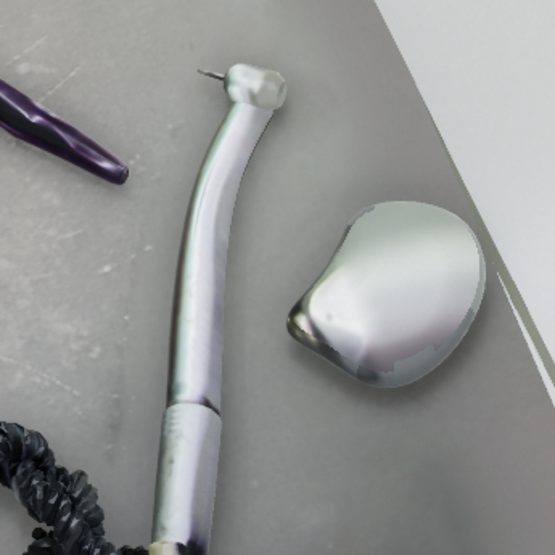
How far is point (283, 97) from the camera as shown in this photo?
1.077 metres

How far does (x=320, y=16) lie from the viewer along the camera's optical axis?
109.7 cm

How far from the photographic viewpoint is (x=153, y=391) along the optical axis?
3.436 ft

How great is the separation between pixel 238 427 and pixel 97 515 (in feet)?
0.182

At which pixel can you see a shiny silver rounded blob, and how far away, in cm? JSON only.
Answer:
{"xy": [415, 290], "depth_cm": 103.3}

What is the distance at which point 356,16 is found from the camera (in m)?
1.096

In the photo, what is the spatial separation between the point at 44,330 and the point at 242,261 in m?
0.061

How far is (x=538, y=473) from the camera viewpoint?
1033 mm

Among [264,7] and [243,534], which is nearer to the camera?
[243,534]

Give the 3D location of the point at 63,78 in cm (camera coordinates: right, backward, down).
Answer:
(-6.4, -109.1, -6.0)

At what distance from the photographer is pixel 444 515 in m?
1.029

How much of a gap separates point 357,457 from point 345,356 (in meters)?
0.030

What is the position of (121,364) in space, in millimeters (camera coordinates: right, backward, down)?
(-45, -1051, 25)

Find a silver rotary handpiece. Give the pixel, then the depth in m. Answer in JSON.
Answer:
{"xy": [211, 205], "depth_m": 1.059}

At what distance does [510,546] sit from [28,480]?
0.136 metres

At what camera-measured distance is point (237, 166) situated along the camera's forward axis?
3.504 ft

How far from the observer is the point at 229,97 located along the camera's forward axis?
107.7 cm
